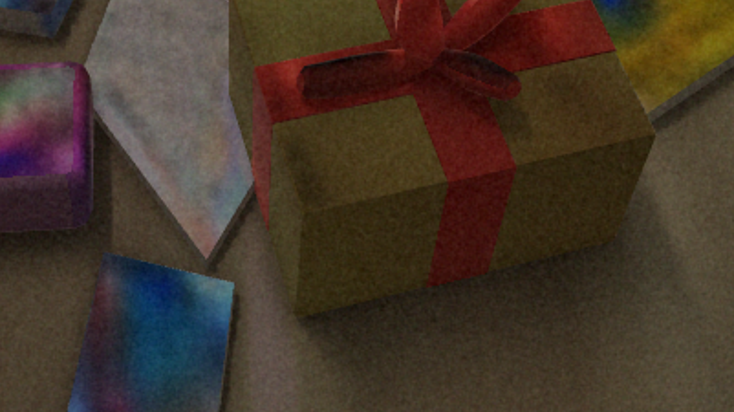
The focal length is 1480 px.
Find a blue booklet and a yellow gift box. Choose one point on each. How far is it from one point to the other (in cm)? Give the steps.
Blue booklet: at (160, 398), depth ≈ 81.7 cm
Yellow gift box: at (412, 160), depth ≈ 79.6 cm
Difference in the image plane ≈ 19.2 cm
Depth difference = 81.7 − 79.6 = 2.1 cm
Distance = √(difference in the image plane² + depth difference²) = √(19.2² + 2.1²) = 19.3 cm
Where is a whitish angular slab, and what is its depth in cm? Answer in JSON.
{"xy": [196, 182], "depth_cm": 90.3}
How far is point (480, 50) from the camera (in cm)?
84.3
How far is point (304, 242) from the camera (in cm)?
79.3
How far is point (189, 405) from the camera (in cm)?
81.5
